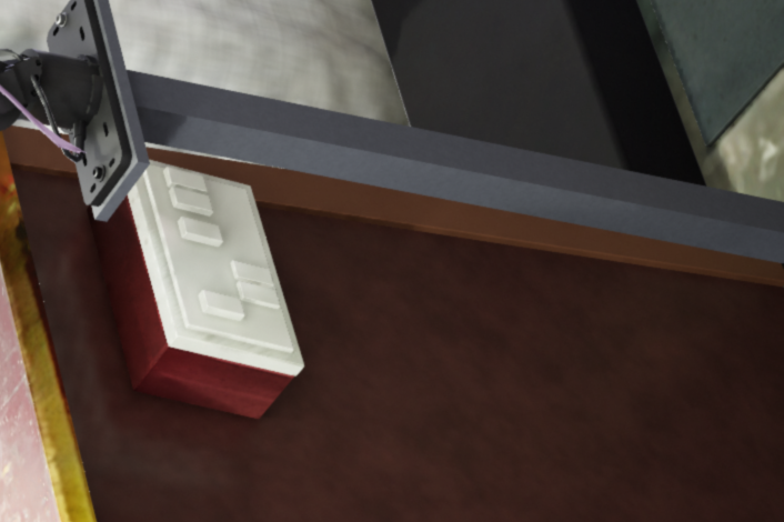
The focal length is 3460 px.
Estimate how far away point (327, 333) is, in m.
3.37
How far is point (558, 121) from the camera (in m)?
4.02
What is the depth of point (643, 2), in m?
4.12
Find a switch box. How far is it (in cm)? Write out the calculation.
Location: (172, 313)
Endpoints: (154, 161), (229, 411)
Apparent size = sqrt((229 - 154)^2 + (411 - 161)^2) = 261 px
Real size ≈ 24.8 cm
Depth = focal length * real size / apparent size = 3460 * 24.8 / 261 = 328.8 cm
